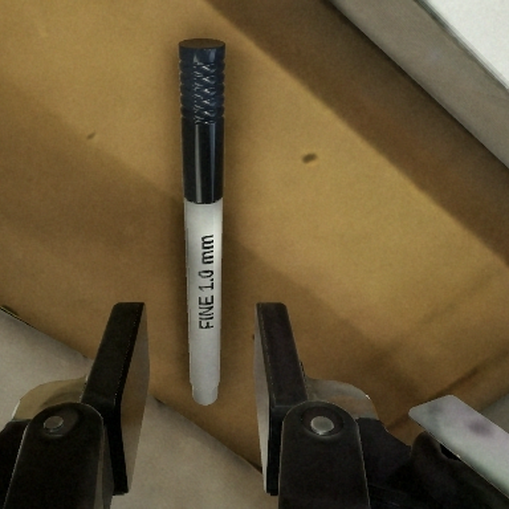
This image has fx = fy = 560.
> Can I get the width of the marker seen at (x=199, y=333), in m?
0.011 m
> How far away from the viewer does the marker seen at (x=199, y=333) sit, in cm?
19.4 cm
